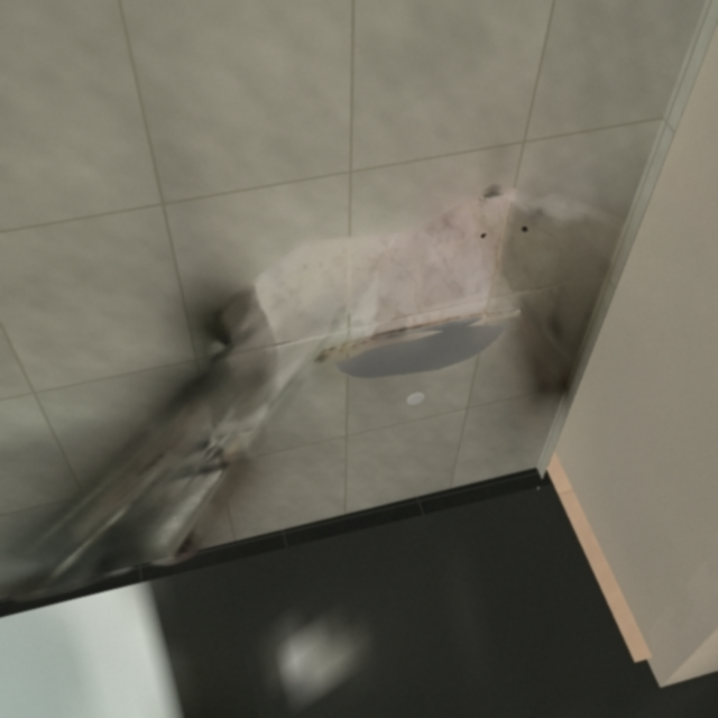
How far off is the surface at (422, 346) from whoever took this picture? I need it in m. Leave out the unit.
1.88
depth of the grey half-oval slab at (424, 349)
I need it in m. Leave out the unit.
1.89
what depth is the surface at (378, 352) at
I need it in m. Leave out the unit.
1.86
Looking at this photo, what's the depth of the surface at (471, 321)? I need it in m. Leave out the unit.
1.86
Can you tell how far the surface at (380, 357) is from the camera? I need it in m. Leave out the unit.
1.87
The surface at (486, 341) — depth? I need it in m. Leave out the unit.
1.94
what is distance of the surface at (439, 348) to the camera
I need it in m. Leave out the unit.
1.90
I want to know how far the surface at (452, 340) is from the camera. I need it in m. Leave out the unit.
1.89
